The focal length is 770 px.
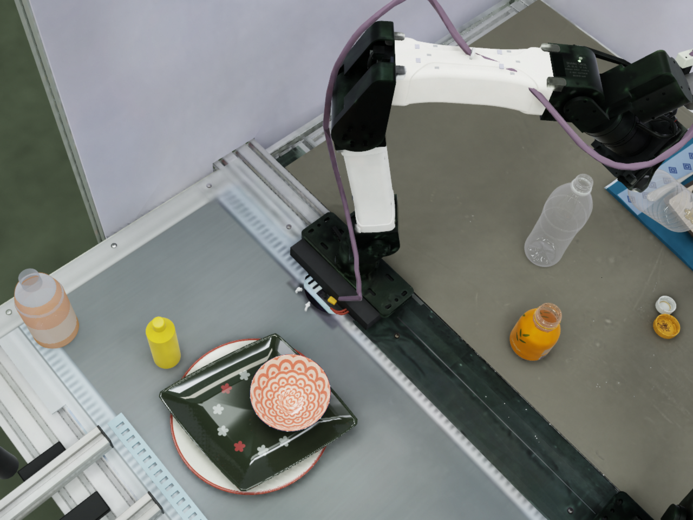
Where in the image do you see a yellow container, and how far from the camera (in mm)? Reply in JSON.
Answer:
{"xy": [161, 344], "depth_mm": 1063}

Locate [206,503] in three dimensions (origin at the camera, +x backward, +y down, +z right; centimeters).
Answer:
(-104.7, 33.1, -19.1)

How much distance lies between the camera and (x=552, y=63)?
2.823ft

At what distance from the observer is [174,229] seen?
1262mm

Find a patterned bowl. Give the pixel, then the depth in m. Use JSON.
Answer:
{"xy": [274, 389], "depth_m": 1.099}

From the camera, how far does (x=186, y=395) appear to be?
3.596 ft

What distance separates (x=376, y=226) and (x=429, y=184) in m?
0.311

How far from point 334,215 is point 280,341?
9.72 inches

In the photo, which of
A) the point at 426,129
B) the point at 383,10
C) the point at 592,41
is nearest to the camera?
the point at 383,10

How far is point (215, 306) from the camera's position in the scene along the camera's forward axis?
3.930 ft

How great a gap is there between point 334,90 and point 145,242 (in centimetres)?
48.4

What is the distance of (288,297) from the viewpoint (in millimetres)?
1218

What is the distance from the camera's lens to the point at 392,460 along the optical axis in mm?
1101

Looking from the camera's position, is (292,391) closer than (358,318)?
Yes

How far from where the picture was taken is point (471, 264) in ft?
4.219

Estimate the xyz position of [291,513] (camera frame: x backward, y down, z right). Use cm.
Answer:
(-105.1, 34.6, -7.6)

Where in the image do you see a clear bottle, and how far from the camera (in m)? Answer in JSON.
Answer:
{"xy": [553, 244], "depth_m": 1.229}

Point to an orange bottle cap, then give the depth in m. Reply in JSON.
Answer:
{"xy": [666, 321], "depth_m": 1.263}

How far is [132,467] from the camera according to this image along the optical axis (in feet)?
3.484

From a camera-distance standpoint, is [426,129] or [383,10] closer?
[383,10]

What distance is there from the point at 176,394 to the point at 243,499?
0.174m
